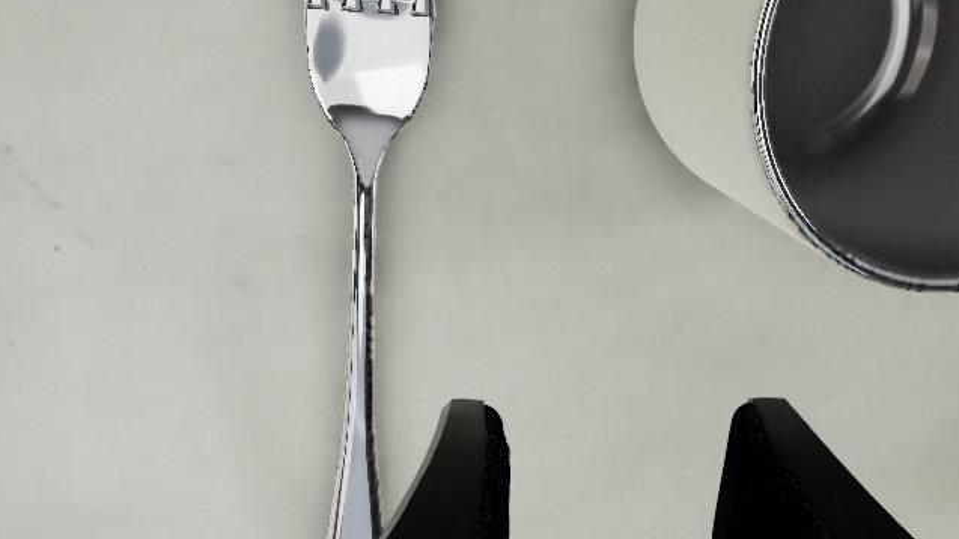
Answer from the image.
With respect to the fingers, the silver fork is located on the left.
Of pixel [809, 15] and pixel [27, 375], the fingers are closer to pixel [809, 15].
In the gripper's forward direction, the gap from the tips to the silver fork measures 131 mm.
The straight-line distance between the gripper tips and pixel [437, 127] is 135 mm.
